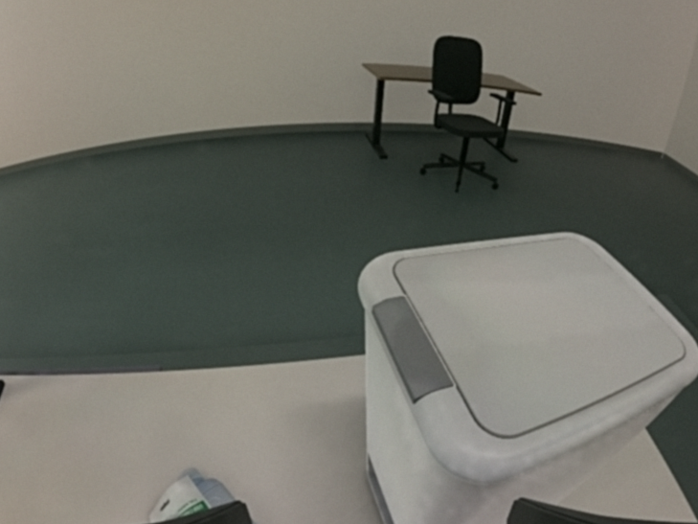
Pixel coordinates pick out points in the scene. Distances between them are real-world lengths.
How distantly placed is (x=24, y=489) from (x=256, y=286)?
1.578 m

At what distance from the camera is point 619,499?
0.424m

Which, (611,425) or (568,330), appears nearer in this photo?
(611,425)

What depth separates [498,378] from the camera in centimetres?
20.4

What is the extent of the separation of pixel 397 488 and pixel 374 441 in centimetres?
6.9

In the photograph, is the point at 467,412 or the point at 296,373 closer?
the point at 467,412

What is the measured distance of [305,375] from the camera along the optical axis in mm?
626

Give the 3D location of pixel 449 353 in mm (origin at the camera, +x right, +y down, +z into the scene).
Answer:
(57, 52, 220)

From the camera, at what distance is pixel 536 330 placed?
235 millimetres

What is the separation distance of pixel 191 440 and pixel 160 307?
1.474 m

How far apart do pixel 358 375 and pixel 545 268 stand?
0.407 m

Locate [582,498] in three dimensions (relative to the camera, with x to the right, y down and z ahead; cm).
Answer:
(33.3, 33.6, 43.6)

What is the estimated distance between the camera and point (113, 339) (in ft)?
5.332

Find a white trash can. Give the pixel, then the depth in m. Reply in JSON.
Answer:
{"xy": [597, 338], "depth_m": 0.229}

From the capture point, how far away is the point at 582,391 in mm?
195

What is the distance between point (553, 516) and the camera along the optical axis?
0.067 meters

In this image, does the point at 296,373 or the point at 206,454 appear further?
the point at 296,373

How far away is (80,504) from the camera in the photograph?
1.328 ft
